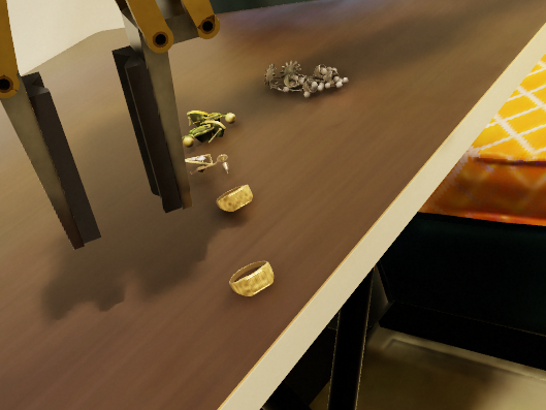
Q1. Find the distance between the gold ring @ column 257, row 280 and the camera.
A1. approx. 29 centimetres

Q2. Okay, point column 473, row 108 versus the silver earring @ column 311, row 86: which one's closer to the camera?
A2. point column 473, row 108

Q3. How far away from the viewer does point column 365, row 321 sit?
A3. approx. 50 centimetres

